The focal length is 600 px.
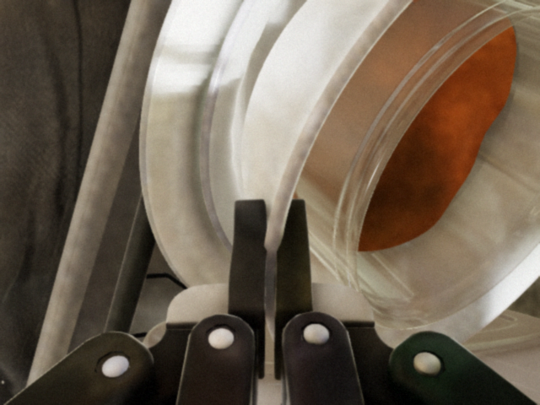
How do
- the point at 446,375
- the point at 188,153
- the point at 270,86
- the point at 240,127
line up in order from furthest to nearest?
the point at 240,127 → the point at 188,153 → the point at 270,86 → the point at 446,375

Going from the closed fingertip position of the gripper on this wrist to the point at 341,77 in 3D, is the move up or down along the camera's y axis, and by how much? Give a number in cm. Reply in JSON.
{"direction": "up", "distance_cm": 3.0}

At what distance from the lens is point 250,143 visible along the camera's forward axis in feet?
0.509

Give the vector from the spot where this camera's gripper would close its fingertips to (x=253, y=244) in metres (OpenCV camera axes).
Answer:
(-0.003, 0.002, -0.021)

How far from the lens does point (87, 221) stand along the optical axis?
0.254m

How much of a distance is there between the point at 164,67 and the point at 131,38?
2.10 inches

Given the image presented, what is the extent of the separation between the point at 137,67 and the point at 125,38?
1.2 centimetres

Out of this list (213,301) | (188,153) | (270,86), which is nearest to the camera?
(213,301)

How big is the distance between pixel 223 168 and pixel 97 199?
0.073 meters

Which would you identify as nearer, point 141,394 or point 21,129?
point 141,394

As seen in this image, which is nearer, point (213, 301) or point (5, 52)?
point (213, 301)

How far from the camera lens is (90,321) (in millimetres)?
311

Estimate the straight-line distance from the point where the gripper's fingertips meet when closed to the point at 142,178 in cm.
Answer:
6.4

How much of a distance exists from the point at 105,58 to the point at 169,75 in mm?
103

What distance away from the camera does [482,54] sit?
0.601 feet

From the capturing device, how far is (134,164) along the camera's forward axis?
27.2cm

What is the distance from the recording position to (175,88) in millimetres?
181

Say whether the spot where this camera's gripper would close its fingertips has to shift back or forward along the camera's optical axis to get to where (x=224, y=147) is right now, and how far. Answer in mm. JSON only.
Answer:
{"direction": "forward", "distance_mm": 51}

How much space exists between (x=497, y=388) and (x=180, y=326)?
0.058 meters

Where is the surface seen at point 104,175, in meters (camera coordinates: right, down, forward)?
(-0.068, -0.011, 0.245)

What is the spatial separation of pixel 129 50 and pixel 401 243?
122mm

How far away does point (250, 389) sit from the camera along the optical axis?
98mm

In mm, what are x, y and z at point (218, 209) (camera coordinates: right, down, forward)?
(-18, 3, 212)

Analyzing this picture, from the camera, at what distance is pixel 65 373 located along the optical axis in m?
0.100

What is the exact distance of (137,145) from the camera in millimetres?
267

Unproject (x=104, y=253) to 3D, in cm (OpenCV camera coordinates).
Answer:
(-8.0, 2.5, 29.0)

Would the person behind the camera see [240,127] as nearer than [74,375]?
No
